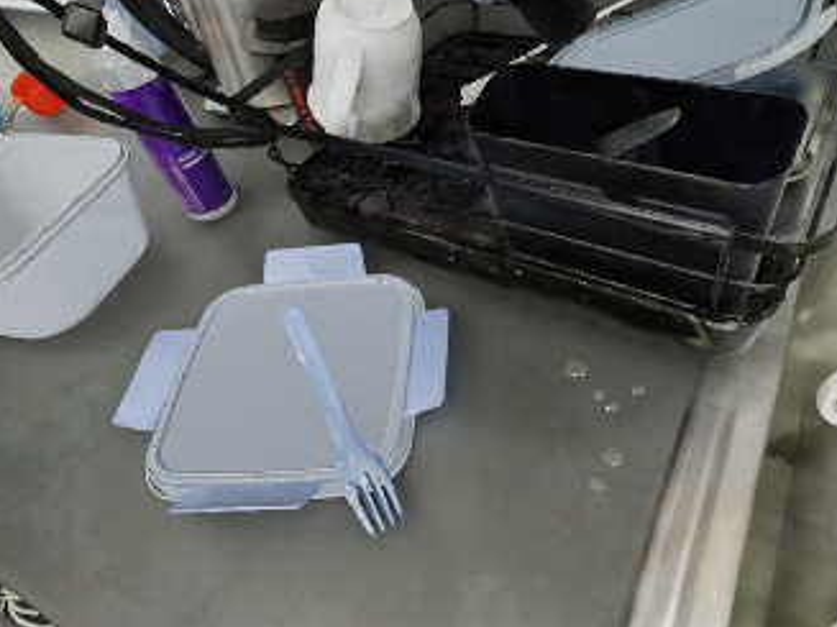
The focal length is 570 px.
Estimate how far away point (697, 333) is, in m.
0.326
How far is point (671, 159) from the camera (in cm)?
30.4
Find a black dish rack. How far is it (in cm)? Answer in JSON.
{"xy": [485, 177], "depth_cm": 30.8}
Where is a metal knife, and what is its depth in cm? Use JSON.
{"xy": [628, 142], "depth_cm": 24.6}
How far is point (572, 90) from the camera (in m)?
0.302
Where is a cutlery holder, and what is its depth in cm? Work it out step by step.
Pixel: (705, 162)
Edges: (476, 97), (790, 168)
Apparent span = sqrt((790 - 476)^2 + (168 - 97)^2) = 322 px
Real span ≈ 16.0 cm
Depth = focal length * real span / apparent span = 570 * 16.0 / 322 = 28.3 cm
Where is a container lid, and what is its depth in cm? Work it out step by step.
Pixel: (267, 431)
Edges: (153, 491), (421, 298)
Apparent span = sqrt((421 - 153)^2 + (491 - 298)^2) = 330 px
Real span ≈ 20.5 cm
Depth = focal length * real span / apparent span = 570 * 20.5 / 330 = 35.4 cm
